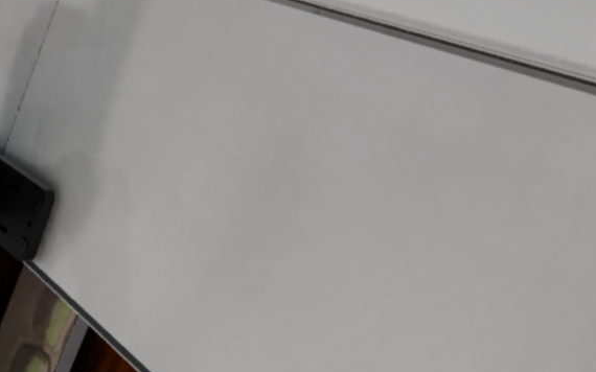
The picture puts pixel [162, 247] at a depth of 0.450 m.
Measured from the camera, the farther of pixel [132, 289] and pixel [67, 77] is pixel [67, 77].
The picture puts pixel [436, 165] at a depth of 0.354 m.
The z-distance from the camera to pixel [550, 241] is 0.320 m.
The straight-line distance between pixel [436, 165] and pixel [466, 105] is 0.036 m.
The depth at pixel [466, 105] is 0.351 m.
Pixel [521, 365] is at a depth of 0.318 m.
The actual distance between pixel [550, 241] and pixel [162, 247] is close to 0.258 m.
